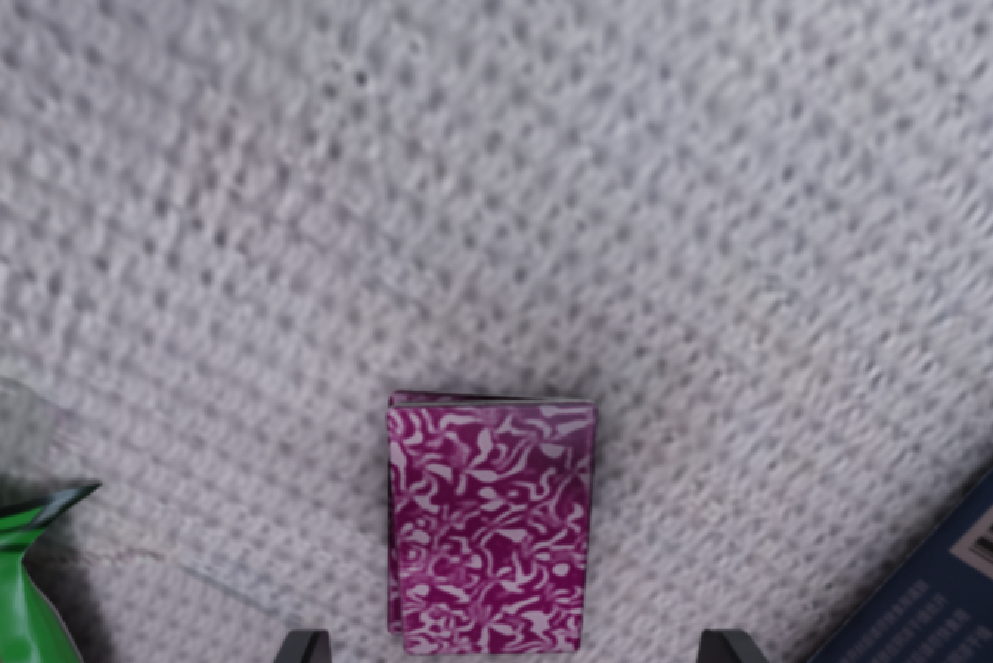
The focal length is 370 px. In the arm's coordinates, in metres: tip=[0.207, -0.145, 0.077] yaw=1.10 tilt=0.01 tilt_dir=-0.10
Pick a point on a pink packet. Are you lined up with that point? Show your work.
Pink packet: pixel (472, 470)
Going straight down, the gripper lands at: (502, 542)
Offset right in the image ≈ -0.009 m
Offset up in the image ≈ 0.024 m
Image right, in the arm's axes = (cos(yaw), sin(yaw)) = (cos(1.10), sin(1.10)) = (0.454, 0.891)
Image up, in the arm's axes = (-sin(yaw), cos(yaw)) = (-0.891, 0.454)
Move = offset right × image right + offset up × image up = -0.009 × (0.454, 0.891) + 0.024 × (-0.891, 0.454) = (-0.025, 0.003) m
Target = tip + move = (0.207, -0.145) + (-0.025, 0.003) = (0.182, -0.142) m
Length of the move = √((-0.025)² + 0.003²) = 0.025 m
Lined up (within 0.02 m)? 0.025 ≥ 0.02, so no
